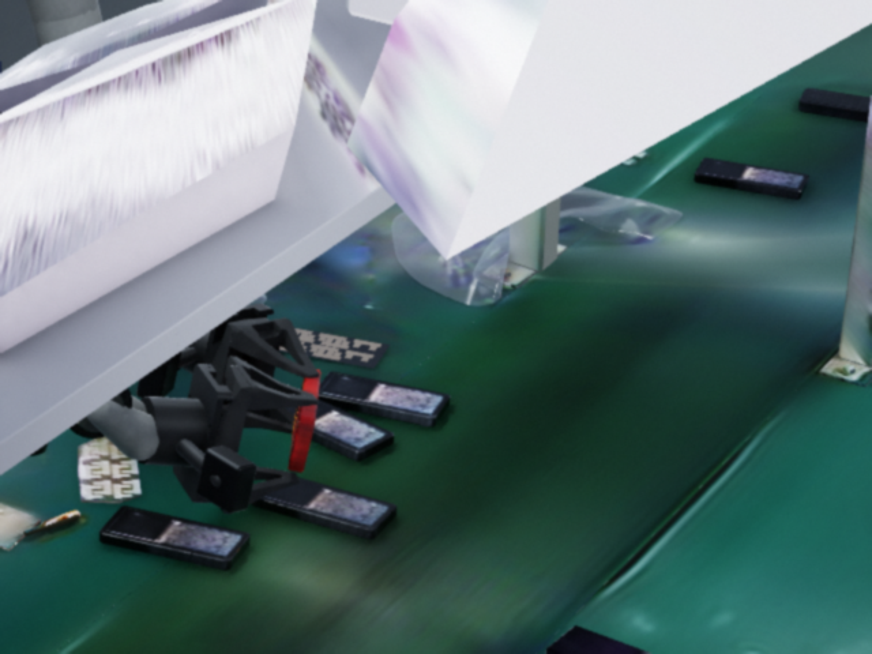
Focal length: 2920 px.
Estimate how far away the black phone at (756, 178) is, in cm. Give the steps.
Physical span ~ 12.8 cm
Edges: (696, 169), (806, 187)
Apparent span = sqrt((806 - 696)**2 + (187 - 169)**2) = 111 px
Depth = focal length * physical span / apparent span = 2920 * 12.8 / 111 = 336.7 cm
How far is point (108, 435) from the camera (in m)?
2.374
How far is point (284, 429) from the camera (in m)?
2.576
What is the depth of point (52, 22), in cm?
284.6
